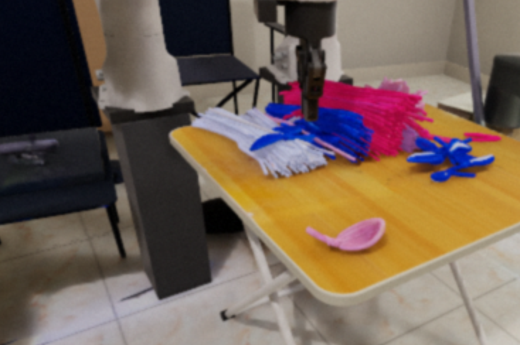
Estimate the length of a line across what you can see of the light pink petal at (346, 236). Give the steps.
Real size ≈ 8.2 cm
Edge pixels: (318, 240), (385, 231)
Size in the image = √((385 − 318)² + (240 − 231)²) = 68 px
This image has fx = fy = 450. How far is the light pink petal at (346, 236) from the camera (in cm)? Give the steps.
Depth = focal length × real size / size in the image = 450 × 8.2 / 68 = 54.3 cm
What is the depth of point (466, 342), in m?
1.065
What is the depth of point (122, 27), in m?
0.841
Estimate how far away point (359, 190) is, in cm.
69.9
